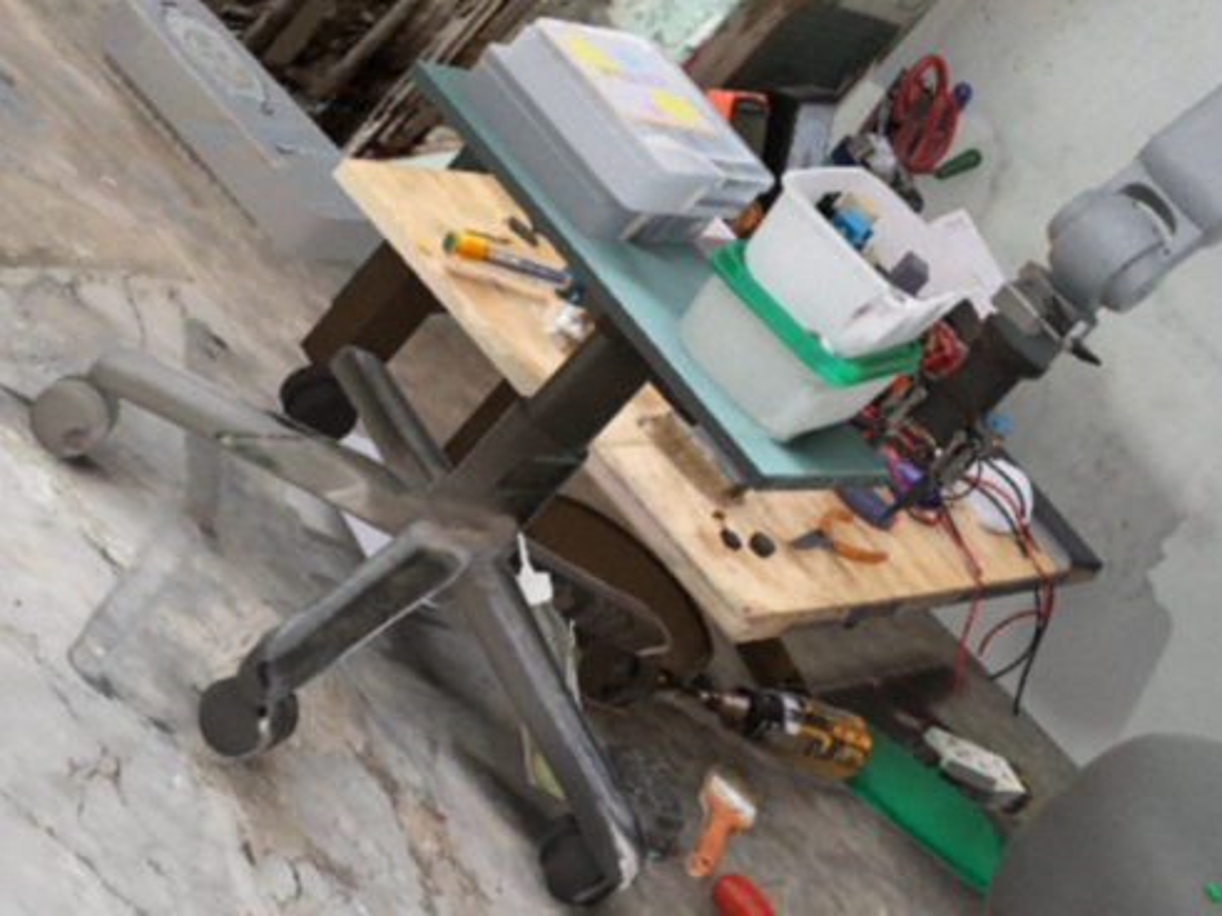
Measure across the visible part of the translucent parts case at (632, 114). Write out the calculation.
Physical size: about 20.3 cm
Edges: (548, 17), (722, 218)
Size in the image = sqrt((722 - 548)^2 + (218 - 17)^2) = 266 px
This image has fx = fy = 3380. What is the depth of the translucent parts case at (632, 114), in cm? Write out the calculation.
Depth = focal length * physical size / size in the image = 3380 * 20.3 / 266 = 257.9 cm
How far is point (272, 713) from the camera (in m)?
2.295
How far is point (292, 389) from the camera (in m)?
2.781
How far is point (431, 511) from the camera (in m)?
2.512
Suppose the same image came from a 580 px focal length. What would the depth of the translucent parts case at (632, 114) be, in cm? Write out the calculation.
Depth = focal length * physical size / size in the image = 580 * 20.3 / 266 = 44.3 cm
